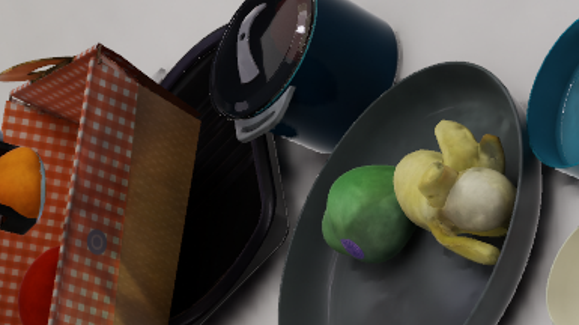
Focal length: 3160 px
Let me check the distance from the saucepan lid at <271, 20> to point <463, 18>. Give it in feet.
0.5
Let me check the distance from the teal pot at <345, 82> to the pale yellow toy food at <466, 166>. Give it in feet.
0.6
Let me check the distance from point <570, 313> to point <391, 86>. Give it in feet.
1.2
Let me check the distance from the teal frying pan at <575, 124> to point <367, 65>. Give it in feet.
0.7
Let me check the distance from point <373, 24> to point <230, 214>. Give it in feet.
0.7
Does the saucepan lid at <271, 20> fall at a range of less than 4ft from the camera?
No.
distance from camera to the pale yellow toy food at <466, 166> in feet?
6.7
